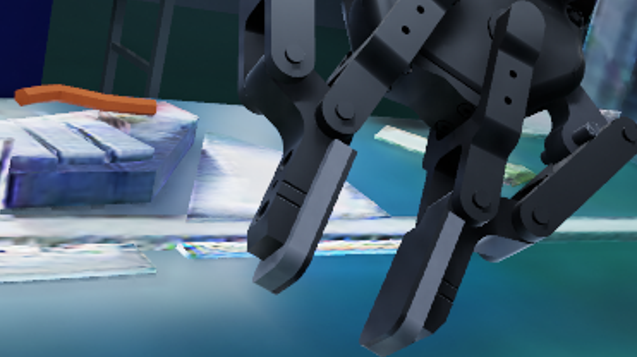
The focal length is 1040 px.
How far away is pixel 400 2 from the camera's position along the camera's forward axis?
27.9 centimetres

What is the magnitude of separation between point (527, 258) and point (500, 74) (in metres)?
0.884

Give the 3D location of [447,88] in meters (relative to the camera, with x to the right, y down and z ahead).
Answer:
(0.036, -0.025, 0.287)

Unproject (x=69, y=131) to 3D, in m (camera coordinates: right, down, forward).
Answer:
(-0.237, -0.045, 1.010)

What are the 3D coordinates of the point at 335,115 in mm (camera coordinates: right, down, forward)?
(5, -16, 263)

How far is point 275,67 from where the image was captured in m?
0.262

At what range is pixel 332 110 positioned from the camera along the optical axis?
0.263 metres

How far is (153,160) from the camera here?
1.021 meters

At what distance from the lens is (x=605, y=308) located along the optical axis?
1.039 m

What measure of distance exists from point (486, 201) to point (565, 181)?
0.100 feet

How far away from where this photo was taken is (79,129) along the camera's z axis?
3.357 ft

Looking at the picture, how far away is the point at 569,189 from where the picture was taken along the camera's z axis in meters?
0.287

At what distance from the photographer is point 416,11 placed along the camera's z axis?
28.0 cm

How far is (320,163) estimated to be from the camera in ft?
0.859
